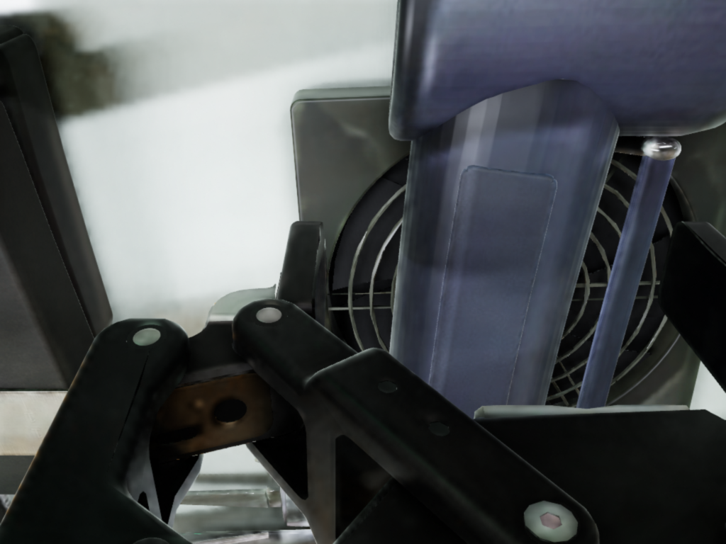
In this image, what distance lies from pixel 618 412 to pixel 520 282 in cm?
6.7

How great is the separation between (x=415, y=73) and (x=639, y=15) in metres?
0.043

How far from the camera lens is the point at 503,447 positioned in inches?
3.19

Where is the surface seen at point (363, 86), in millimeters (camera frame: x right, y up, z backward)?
(0, 52, -195)

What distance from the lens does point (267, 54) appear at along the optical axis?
0.191 metres

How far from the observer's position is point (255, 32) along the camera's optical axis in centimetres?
18.8

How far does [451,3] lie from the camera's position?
13.3 centimetres

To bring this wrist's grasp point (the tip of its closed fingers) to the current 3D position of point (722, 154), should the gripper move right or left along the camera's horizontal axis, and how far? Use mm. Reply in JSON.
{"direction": "right", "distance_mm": 68}

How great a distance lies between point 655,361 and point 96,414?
0.189 meters

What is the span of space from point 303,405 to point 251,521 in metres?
0.200

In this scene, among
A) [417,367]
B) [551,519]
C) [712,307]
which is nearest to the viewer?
[551,519]

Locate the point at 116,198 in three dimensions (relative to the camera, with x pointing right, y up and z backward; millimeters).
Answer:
(-74, 22, -211)

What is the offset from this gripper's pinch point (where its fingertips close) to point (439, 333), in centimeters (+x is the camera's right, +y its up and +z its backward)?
(-1.2, -2.3, -0.4)

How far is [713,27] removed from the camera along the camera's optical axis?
0.131 m

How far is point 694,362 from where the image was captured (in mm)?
226

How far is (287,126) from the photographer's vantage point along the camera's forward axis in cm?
20.1

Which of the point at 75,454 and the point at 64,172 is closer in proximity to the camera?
the point at 75,454

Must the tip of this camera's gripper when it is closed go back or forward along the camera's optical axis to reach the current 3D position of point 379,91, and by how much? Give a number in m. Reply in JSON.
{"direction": "forward", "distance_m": 0.021}

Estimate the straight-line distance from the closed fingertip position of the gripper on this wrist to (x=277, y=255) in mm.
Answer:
78

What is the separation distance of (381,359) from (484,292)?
74 mm

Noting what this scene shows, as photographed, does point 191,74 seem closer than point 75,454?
No

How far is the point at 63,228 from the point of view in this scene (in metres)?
0.196

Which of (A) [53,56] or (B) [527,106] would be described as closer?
(B) [527,106]

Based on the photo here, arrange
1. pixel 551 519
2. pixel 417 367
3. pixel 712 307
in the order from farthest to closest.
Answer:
pixel 417 367, pixel 712 307, pixel 551 519

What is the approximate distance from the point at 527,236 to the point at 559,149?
0.067 ft

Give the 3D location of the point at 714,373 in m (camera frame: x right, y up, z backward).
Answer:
(0.070, -0.020, -0.139)

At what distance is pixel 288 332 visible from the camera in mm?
109
